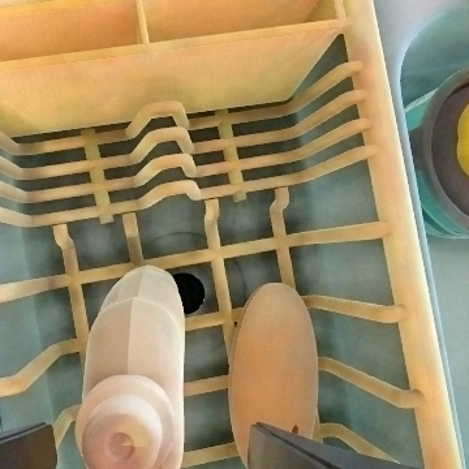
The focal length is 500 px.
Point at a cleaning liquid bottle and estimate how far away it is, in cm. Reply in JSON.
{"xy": [143, 392], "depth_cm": 9.5}
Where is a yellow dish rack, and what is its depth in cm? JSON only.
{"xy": [209, 59], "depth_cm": 14.4}
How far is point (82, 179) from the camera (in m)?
0.192
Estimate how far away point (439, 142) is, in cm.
18.1
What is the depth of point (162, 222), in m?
0.194
